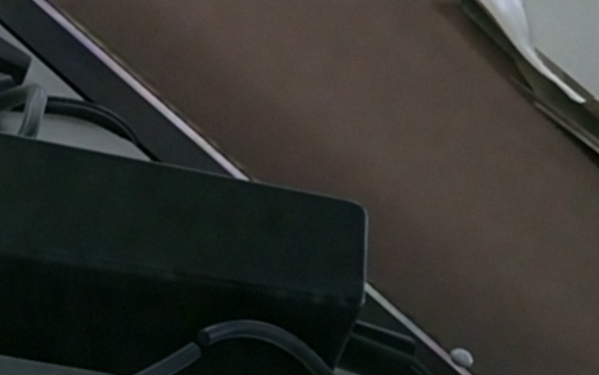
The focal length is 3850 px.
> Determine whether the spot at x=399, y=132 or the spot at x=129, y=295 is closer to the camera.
spot at x=129, y=295
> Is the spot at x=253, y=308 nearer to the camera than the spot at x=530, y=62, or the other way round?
spot at x=253, y=308
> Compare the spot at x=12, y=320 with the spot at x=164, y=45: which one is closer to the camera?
spot at x=12, y=320
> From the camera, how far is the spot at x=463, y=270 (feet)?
4.4
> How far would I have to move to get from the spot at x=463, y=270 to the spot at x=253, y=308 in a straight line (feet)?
0.5
